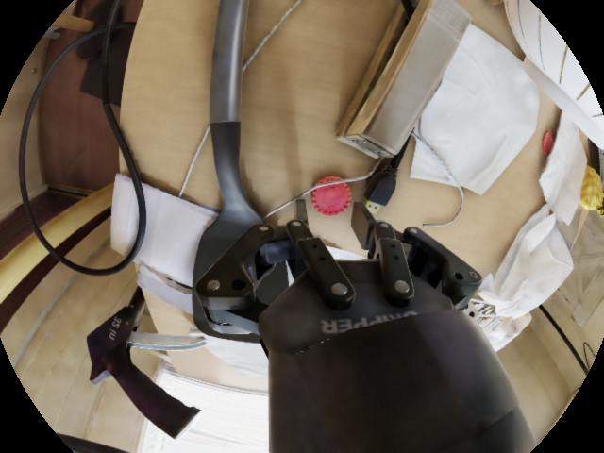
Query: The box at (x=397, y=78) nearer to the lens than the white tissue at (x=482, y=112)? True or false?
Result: true
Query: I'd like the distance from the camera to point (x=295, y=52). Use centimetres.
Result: Looks like 12.1 cm.
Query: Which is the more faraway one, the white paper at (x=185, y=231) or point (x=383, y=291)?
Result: The white paper at (x=185, y=231) is farther.
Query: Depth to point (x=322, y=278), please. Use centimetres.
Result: I'd say 8.1 cm.
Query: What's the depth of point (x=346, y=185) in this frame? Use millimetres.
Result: About 167 mm.
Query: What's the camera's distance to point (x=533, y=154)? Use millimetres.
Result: Depth: 156 mm.
